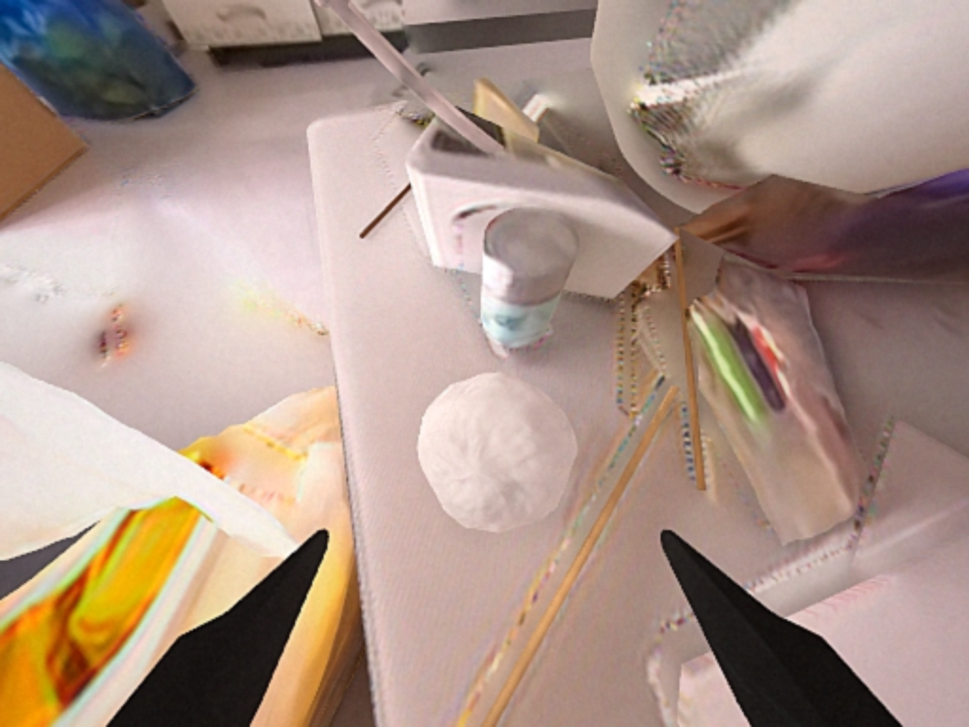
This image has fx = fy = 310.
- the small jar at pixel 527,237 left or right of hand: right
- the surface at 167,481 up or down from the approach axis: down
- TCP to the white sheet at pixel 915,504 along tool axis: 4.1 cm
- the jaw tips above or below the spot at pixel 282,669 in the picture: above
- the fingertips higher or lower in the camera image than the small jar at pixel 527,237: lower
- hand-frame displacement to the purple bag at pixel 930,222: right: 25.0 cm, up: 10.2 cm, forward: 10.4 cm
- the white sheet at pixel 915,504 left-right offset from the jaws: right: 21.8 cm
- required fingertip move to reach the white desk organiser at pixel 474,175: left: 0.9 cm, up: 12.4 cm, forward: 9.9 cm
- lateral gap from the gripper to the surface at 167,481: left: 20.5 cm
